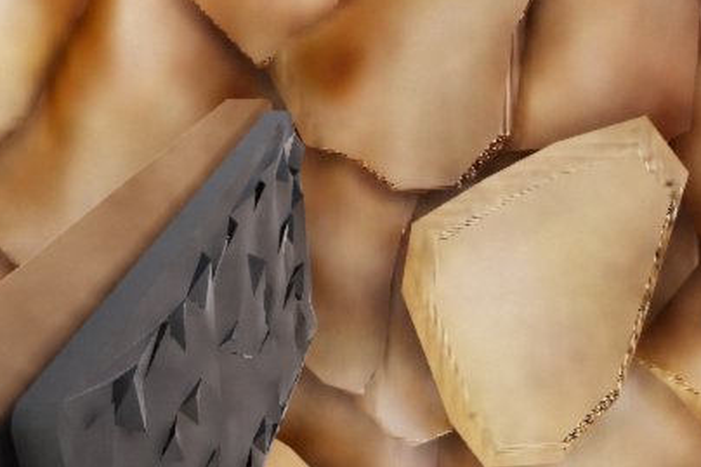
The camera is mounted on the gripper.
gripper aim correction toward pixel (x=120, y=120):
4 centimetres left; 1 centimetre up.
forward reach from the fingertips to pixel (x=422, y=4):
2 centimetres.
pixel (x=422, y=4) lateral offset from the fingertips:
1 centimetre left.
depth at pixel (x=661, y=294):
11 centimetres.
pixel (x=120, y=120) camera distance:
10 centimetres.
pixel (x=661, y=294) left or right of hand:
Right.
